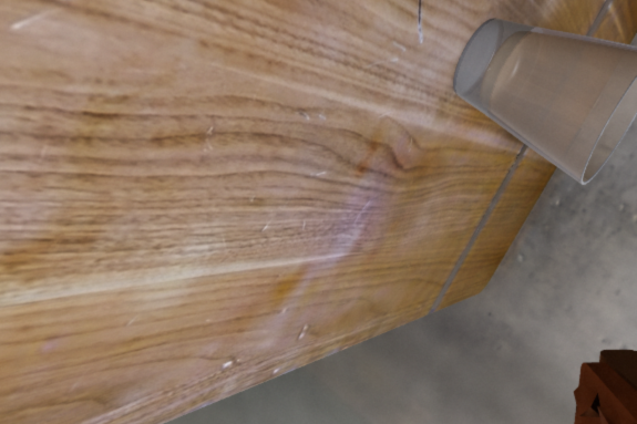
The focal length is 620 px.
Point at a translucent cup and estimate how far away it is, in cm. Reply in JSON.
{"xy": [537, 86], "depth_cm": 38.6}
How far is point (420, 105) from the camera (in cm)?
41.7
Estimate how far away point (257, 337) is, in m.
0.41
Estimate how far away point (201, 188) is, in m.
0.28
